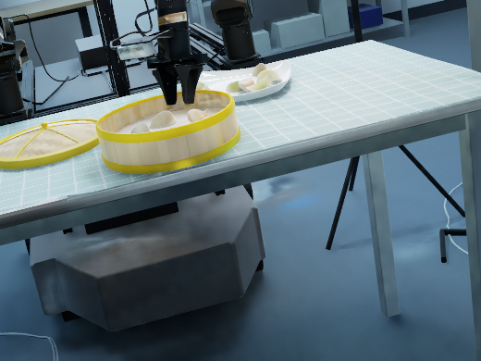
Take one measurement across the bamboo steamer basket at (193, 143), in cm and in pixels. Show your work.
Actual size: about 24.5 cm
Edges: (100, 146), (236, 117)
Apparent size = sqrt((236 - 100)^2 + (146 - 117)^2) = 139 px
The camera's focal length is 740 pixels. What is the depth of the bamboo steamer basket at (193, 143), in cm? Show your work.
Depth = focal length * actual size / apparent size = 740 * 24.5 / 139 = 130.4 cm
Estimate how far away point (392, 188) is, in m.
2.816
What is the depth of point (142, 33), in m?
1.445
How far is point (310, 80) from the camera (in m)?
1.623
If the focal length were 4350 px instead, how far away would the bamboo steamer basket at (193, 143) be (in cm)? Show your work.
Depth = focal length * actual size / apparent size = 4350 * 24.5 / 139 = 766.7 cm
